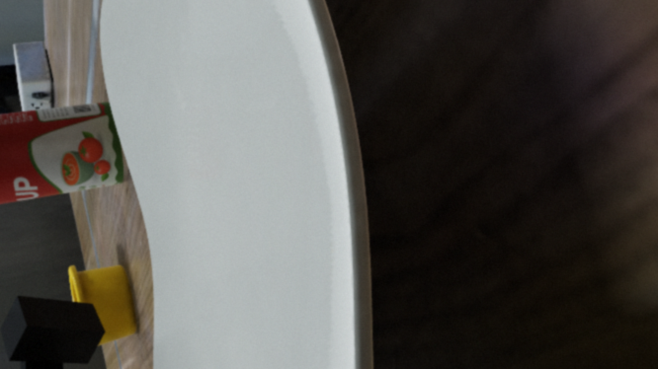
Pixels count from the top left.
Query: How far from the camera would you say the spot at pixel 632,248 is in inches? Reply in plain English.
Result: The range from the camera to the spot at pixel 632,248 is 4 in.
Query: How far from the camera would you say the spot at pixel 296,118 is in inches? Reply in plain English.
Result: The range from the camera to the spot at pixel 296,118 is 5 in.
Query: How far from the camera would you say the spot at pixel 42,189 is in inches? Reply in plain English.
Result: The range from the camera to the spot at pixel 42,189 is 19 in.
Query: How far from the camera would you say the spot at pixel 196,46 is in inches? Reply in plain English.
Result: The range from the camera to the spot at pixel 196,46 is 8 in.
Query: How far from the camera would you say the spot at pixel 518,132 is in inches? Reply in plain English.
Result: The range from the camera to the spot at pixel 518,132 is 5 in.
